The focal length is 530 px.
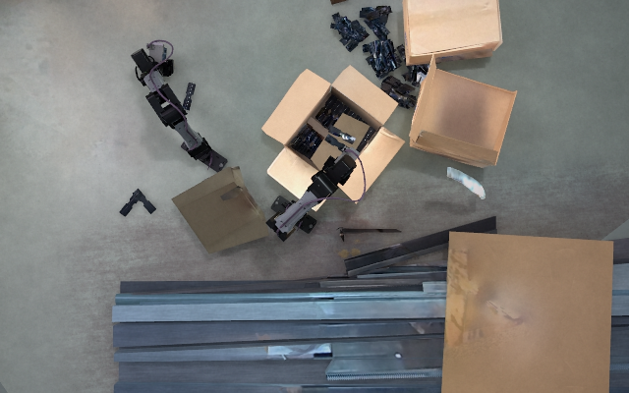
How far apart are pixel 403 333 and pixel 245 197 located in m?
0.857

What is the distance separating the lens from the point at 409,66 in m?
2.325

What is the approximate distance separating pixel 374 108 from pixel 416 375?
3.651 ft

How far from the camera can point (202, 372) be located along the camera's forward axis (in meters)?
2.203

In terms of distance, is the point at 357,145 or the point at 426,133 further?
the point at 357,145

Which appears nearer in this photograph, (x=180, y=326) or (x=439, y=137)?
(x=439, y=137)

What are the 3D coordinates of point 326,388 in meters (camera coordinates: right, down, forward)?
(0.050, 0.789, 2.173)

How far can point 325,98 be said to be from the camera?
2.295 m

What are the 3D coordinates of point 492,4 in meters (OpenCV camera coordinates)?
(0.722, -0.778, 2.141)

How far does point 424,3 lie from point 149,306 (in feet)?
5.384

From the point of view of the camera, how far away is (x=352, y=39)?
228.1 centimetres

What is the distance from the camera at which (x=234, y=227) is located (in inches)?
84.11

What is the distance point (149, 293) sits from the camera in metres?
2.156

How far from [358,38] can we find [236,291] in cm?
119.5

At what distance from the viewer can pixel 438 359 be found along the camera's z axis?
7.189ft

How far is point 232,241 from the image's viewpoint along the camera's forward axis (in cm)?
214.5

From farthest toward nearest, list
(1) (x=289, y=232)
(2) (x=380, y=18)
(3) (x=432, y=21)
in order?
1. (2) (x=380, y=18)
2. (3) (x=432, y=21)
3. (1) (x=289, y=232)
